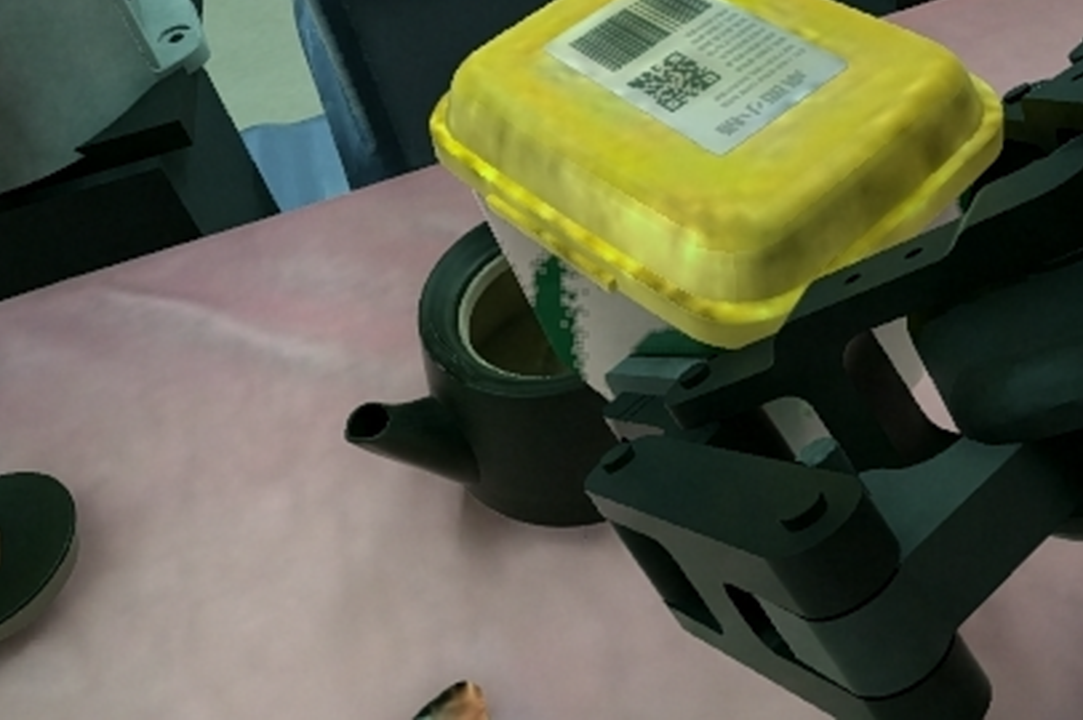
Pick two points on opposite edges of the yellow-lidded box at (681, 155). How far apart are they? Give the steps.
Real span ~ 8.4 cm
Endpoints: (509, 261), (896, 24)
Span in the image = sqrt((896 - 509)**2 + (261 - 24)**2) = 454 px
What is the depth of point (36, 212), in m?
0.503
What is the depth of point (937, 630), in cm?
10.1
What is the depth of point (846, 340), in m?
0.138
